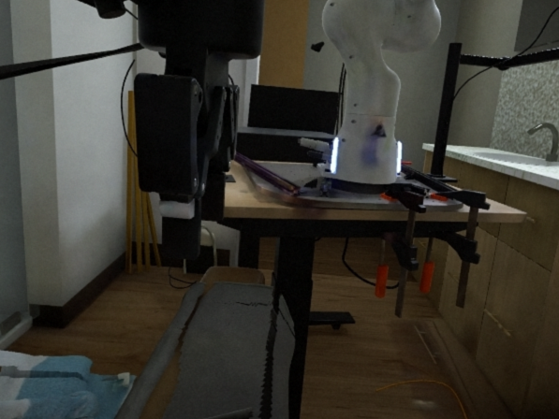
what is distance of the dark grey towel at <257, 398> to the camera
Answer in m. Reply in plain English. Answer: 0.38 m.
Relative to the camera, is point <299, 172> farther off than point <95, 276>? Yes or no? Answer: No.
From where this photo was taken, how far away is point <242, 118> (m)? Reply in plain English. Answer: Around 2.12 m.
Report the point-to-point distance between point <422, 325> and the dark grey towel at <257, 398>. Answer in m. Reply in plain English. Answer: My estimate is 1.74 m.
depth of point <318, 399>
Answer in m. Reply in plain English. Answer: The camera is 1.39 m from point <318, 399>.
